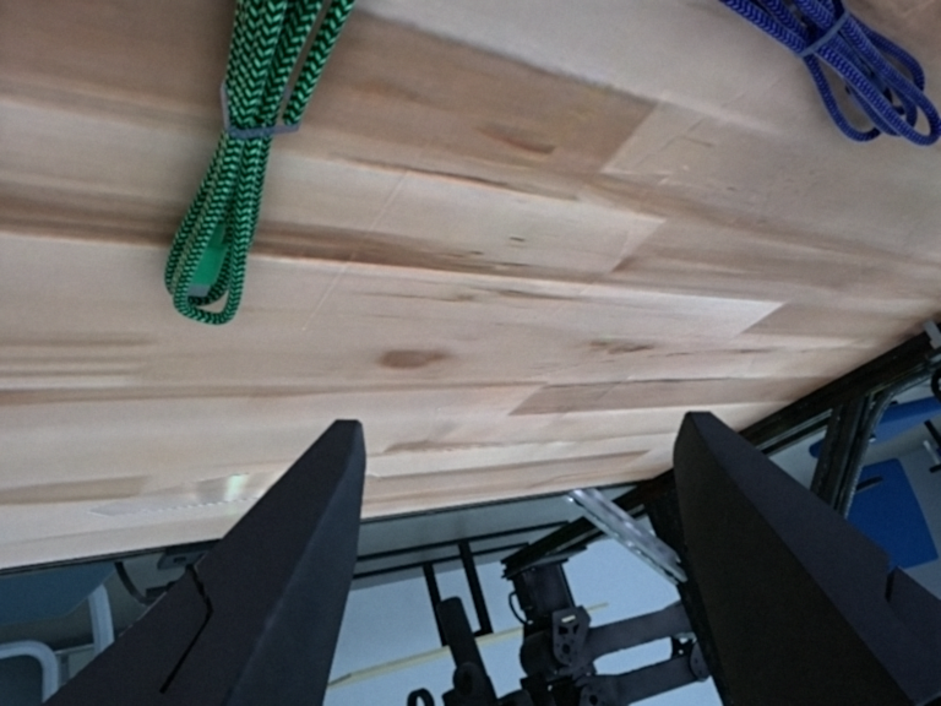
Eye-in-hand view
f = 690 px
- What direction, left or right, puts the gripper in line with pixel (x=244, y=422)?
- left
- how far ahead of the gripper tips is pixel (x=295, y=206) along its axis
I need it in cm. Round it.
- around 10 centimeters
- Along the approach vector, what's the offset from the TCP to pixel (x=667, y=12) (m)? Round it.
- around 0.11 meters
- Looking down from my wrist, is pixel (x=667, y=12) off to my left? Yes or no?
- no
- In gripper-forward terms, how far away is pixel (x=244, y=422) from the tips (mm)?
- around 141 millimeters
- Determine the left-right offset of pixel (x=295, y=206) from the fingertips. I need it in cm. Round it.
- left: 6 centimeters
